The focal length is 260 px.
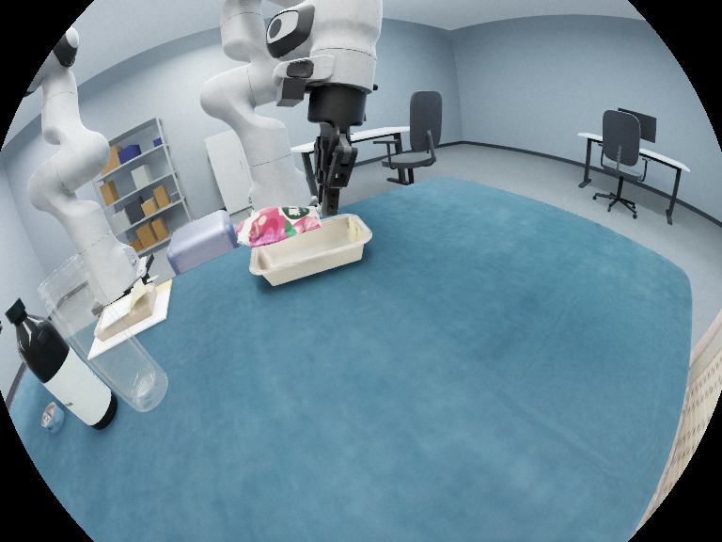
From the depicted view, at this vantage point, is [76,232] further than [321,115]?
Yes

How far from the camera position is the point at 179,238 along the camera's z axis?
59.7 centimetres

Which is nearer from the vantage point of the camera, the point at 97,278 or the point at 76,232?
the point at 76,232

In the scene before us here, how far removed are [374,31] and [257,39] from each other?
36.4 cm

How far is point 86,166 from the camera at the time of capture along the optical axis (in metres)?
0.301

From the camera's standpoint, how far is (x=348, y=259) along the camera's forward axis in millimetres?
387

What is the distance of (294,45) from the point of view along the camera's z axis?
24.8 centimetres

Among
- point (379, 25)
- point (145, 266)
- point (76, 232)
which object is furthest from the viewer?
point (145, 266)

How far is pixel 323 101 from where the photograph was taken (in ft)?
0.871

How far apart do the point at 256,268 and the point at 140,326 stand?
9.96 inches

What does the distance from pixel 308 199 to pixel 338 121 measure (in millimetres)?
371

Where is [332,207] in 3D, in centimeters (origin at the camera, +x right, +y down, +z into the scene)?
(-3.9, -8.6, 34.8)

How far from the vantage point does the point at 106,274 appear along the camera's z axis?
0.401 metres

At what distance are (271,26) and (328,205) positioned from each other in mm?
292

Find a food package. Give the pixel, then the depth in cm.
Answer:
(126, 310), 32.4 cm

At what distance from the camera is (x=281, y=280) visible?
1.222 feet

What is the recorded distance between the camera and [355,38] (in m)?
0.223

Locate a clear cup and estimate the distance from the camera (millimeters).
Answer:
[129,378], 181 millimeters

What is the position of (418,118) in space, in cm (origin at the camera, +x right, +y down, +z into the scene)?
(48.0, -126.8, 188.4)

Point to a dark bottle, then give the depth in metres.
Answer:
(100, 403), 0.172 metres
